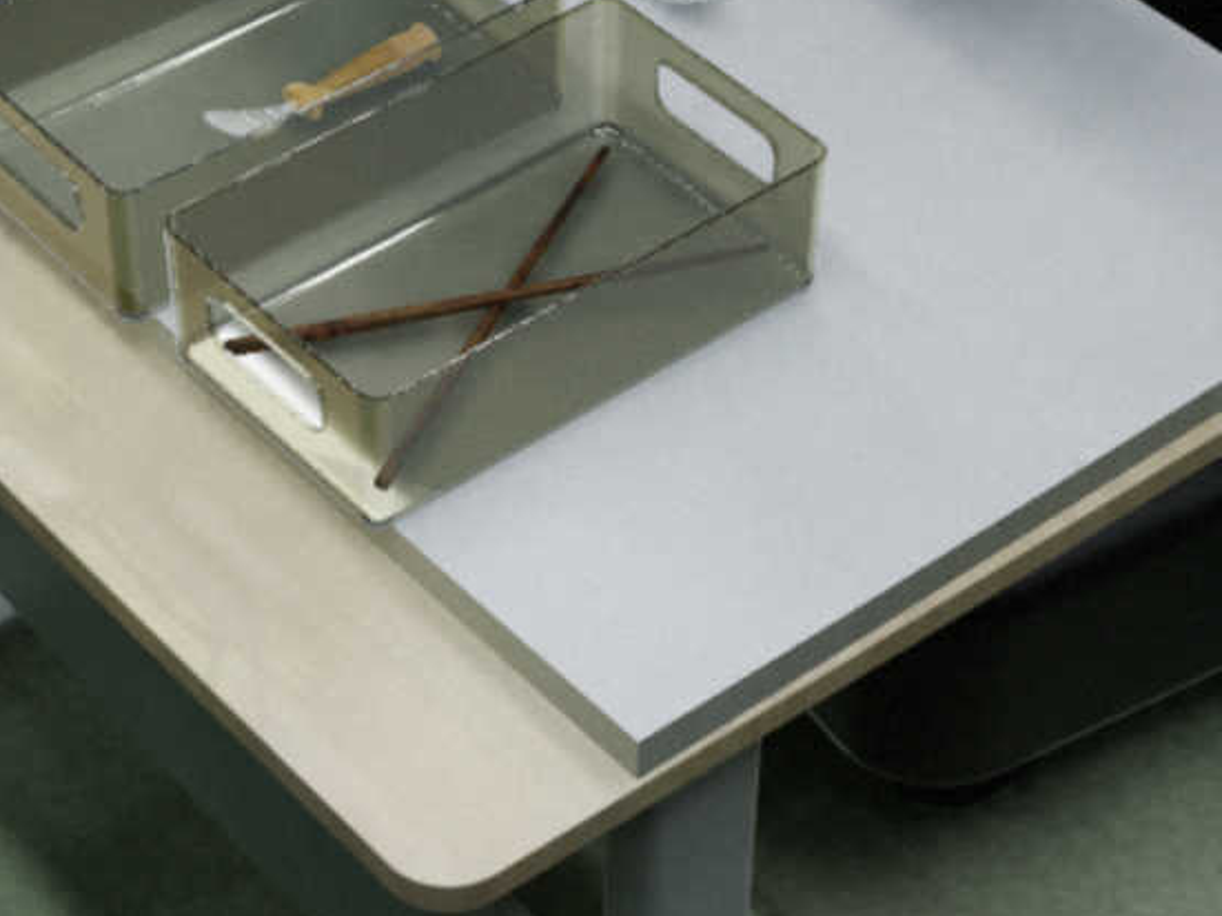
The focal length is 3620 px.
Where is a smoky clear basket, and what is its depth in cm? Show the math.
Position in the image: (482, 178)
Endpoints: (228, 399), (760, 97)
Apparent size = sqrt((760 - 228)^2 + (399 - 97)^2) = 612 px
Actual size ≈ 27.8 cm
Depth = focal length * actual size / apparent size = 3620 * 27.8 / 612 = 164.4 cm
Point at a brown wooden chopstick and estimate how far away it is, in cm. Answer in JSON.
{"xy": [438, 307], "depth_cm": 161.6}
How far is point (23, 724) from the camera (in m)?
2.306
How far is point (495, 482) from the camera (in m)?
1.556
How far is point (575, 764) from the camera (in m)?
1.470
